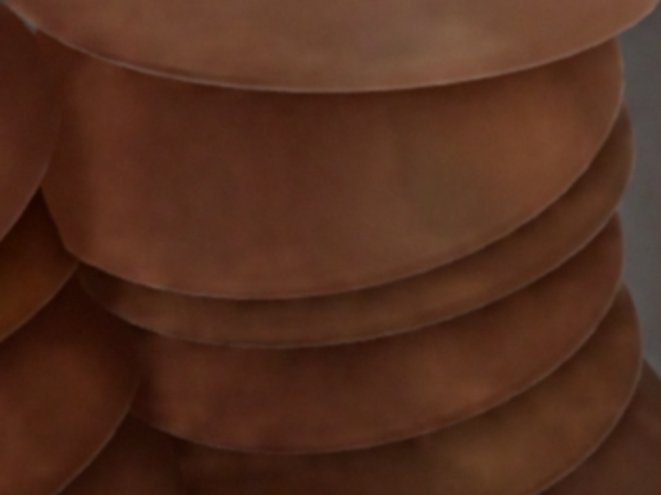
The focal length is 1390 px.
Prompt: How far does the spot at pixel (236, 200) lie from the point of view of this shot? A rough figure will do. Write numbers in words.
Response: Twelve centimetres

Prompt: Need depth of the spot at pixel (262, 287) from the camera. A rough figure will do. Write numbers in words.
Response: Twelve centimetres

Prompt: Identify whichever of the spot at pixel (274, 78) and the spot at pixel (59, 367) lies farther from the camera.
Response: The spot at pixel (59, 367)

